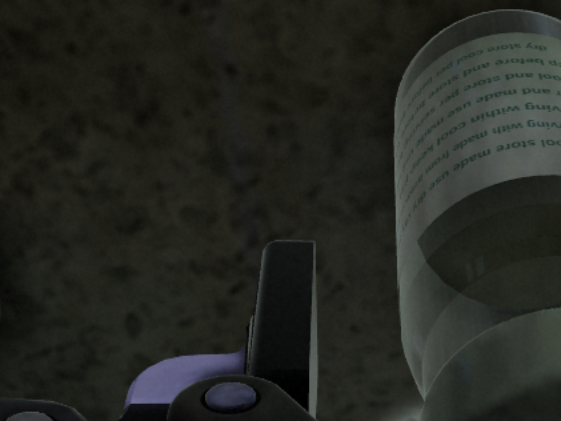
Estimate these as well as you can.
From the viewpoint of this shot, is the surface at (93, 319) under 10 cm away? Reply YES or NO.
NO
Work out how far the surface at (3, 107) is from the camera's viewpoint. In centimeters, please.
26.6 cm
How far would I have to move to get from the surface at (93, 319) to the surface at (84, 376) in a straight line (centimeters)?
1.7 cm
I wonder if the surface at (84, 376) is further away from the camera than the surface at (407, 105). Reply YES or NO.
YES
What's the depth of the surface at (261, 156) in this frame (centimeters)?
26.8 cm
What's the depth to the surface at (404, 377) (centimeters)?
29.7 cm
